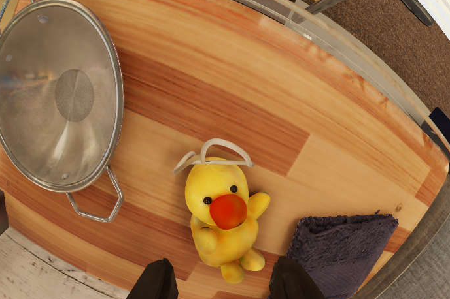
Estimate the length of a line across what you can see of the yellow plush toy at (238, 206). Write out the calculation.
Real span ~ 4.7 cm
Endpoints: (190, 221), (270, 197)
Apparent span = sqrt((270 - 190)**2 + (221 - 197)**2) = 84 px
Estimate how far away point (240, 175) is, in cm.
11.1
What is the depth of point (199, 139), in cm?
12.2
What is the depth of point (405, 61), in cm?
56.7
